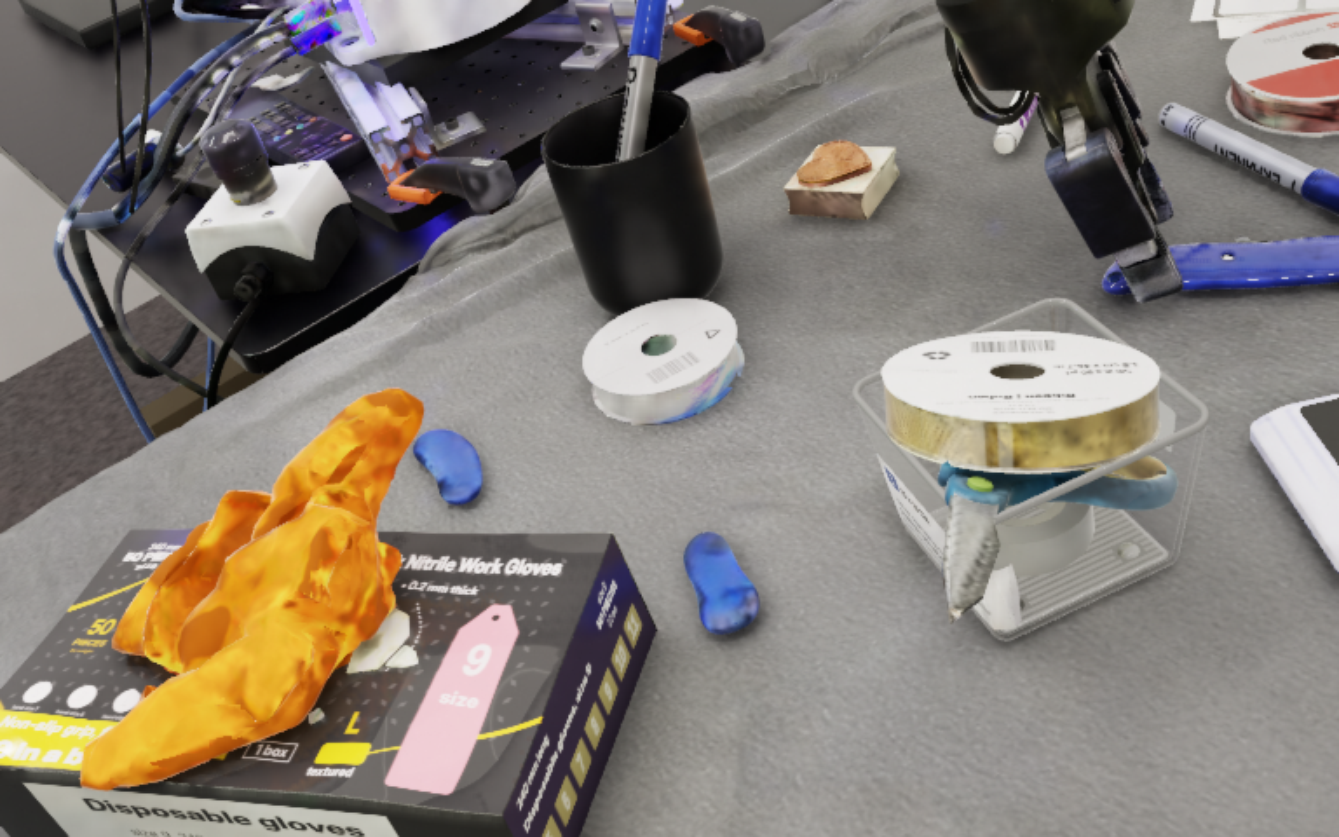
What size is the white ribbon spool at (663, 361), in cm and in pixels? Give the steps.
Physical size ~ 7.7 cm
Endpoints: (593, 385), (737, 337)
Apparent size = sqrt((737 - 593)**2 + (385 - 337)**2) = 152 px
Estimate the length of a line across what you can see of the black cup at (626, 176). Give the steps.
Physical size ~ 11.9 cm
Endpoints: (608, 96), (655, 301)
Apparent size = sqrt((655 - 608)**2 + (301 - 96)**2) = 210 px
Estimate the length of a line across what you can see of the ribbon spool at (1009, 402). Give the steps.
Physical size ~ 9.5 cm
Endpoints: (885, 402), (1159, 402)
Apparent size = 1159 - 885 = 274 px
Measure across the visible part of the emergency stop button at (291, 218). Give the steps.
Physical size ~ 9.9 cm
Endpoints: (206, 205), (358, 229)
Apparent size = sqrt((358 - 206)**2 + (229 - 205)**2) = 154 px
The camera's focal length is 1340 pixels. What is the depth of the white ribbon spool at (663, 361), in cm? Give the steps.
Distance from the camera = focal length * physical size / apparent size = 1340 * 7.7 / 152 = 67.9 cm
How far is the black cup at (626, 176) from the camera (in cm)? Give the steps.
Distance from the camera = focal length * physical size / apparent size = 1340 * 11.9 / 210 = 75.9 cm
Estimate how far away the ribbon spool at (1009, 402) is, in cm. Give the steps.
Distance from the camera = focal length * physical size / apparent size = 1340 * 9.5 / 274 = 46.5 cm
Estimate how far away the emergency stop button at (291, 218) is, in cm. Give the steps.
Distance from the camera = focal length * physical size / apparent size = 1340 * 9.9 / 154 = 86.1 cm
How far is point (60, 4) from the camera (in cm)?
149.5
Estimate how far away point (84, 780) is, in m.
0.49
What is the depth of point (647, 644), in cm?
55.8
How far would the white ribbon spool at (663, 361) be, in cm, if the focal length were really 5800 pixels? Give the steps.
Distance from the camera = focal length * physical size / apparent size = 5800 * 7.7 / 152 = 293.8 cm
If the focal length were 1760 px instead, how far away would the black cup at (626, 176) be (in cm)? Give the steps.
Distance from the camera = focal length * physical size / apparent size = 1760 * 11.9 / 210 = 99.7 cm
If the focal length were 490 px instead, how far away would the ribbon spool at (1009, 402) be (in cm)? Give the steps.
Distance from the camera = focal length * physical size / apparent size = 490 * 9.5 / 274 = 17.0 cm
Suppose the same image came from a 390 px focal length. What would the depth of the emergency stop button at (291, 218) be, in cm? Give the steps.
Distance from the camera = focal length * physical size / apparent size = 390 * 9.9 / 154 = 25.1 cm
